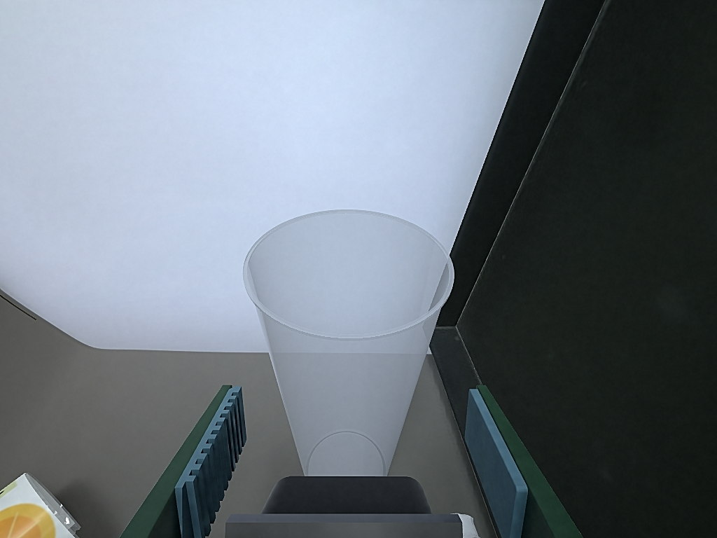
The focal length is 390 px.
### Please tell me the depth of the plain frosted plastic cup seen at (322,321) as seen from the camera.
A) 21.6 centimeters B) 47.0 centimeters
A

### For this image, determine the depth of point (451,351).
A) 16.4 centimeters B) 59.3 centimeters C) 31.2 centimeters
C

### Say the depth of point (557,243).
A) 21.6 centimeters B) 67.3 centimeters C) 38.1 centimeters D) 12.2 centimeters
A

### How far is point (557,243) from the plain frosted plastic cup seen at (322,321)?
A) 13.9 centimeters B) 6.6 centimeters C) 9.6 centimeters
A

